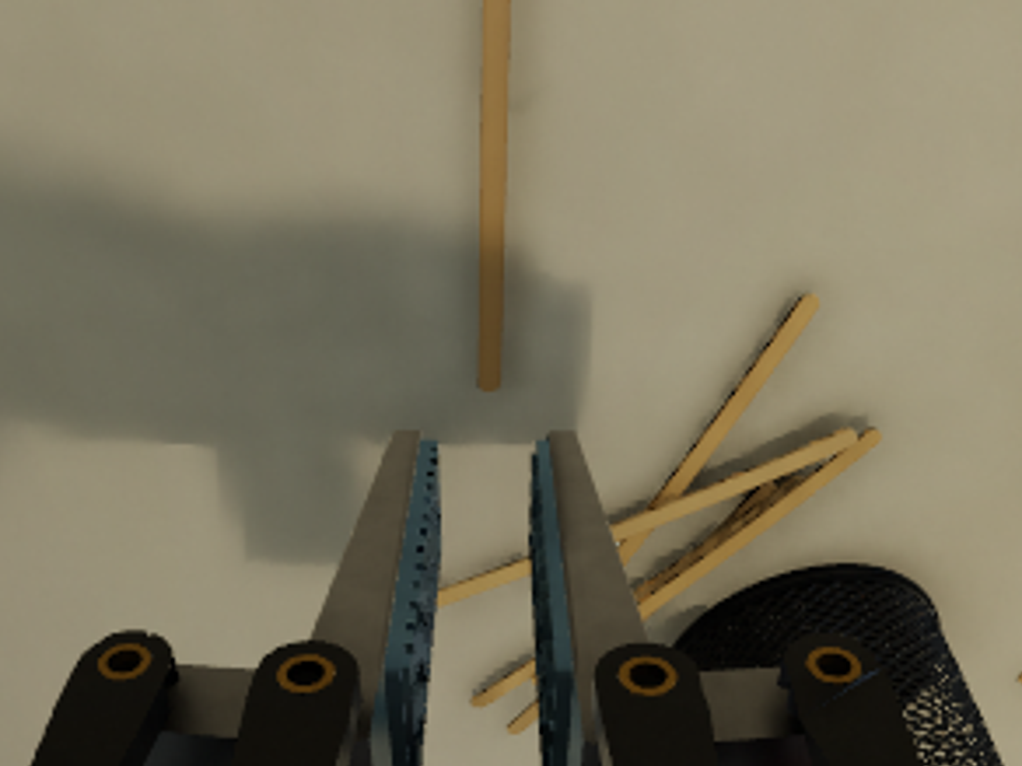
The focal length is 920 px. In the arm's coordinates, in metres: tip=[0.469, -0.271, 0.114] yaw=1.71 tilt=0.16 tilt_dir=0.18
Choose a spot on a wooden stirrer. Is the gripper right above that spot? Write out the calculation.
Wooden stirrer: at (491, 152)
Going straight down, the gripper lands at: (485, 381)
Gap right in the image ≈ 0.001 m
Gap up in the image ≈ 0.049 m
Image right, in the arm's axes = (cos(yaw), sin(yaw)) = (cos(1.71), sin(1.71)) = (-0.139, 0.990)
Image up, in the arm's axes = (-sin(yaw), cos(yaw)) = (-0.990, -0.139)
Move = gap right × image right + gap up × image up = 0.001 × (-0.139, 0.990) + 0.049 × (-0.990, -0.139) = (-0.049, -0.006) m
Target = tip + move = (0.469, -0.271) + (-0.049, -0.006) = (0.420, -0.277) m
Distance to move = √((-0.049)² + (-0.006)²) = 0.049 m
Lined up (within 0.02 m)? 0.049 ≥ 0.02, so no
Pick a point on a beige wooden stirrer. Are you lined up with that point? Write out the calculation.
Beige wooden stirrer: at (834, 445)
Going straight down, the gripper lands at: (485, 381)
Gap right in the image ≈ 0.076 m
Gap up in the image ≈ -0.014 m
Image right, in the arm's axes = (cos(yaw), sin(yaw)) = (cos(1.71), sin(1.71)) = (-0.139, 0.990)
Image up, in the arm's axes = (-sin(yaw), cos(yaw)) = (-0.990, -0.139)
Move = gap right × image right + gap up × image up = 0.076 × (-0.139, 0.990) + (-0.014) × (-0.990, -0.139) = (0.003, 0.077) m
Target = tip + move = (0.469, -0.271) + (0.003, 0.077) = (0.472, -0.194) m
Distance to move = √(0.003² + 0.077²) = 0.077 m
Lined up (within 0.02 m)? 0.077 ≥ 0.02, so no
